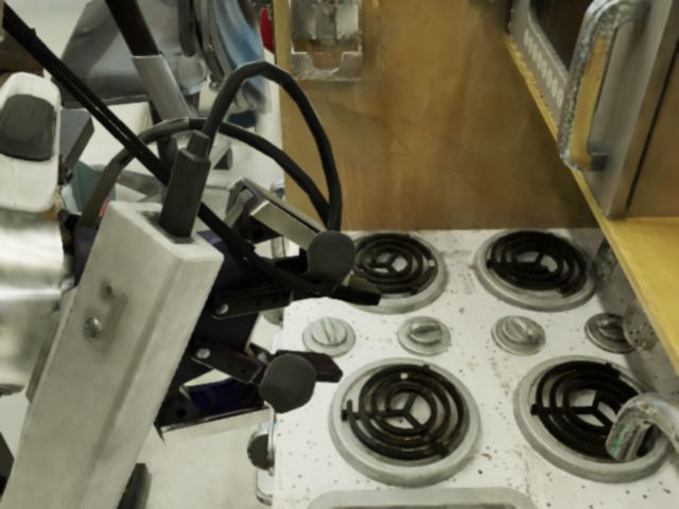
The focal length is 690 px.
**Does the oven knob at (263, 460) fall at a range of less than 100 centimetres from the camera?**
Yes.

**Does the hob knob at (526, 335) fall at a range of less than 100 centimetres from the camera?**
Yes.

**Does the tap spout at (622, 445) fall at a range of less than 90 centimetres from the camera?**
Yes.

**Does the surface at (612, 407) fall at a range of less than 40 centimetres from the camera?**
No.

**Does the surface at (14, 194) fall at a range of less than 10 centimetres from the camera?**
No.

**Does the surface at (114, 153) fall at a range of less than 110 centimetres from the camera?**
No.

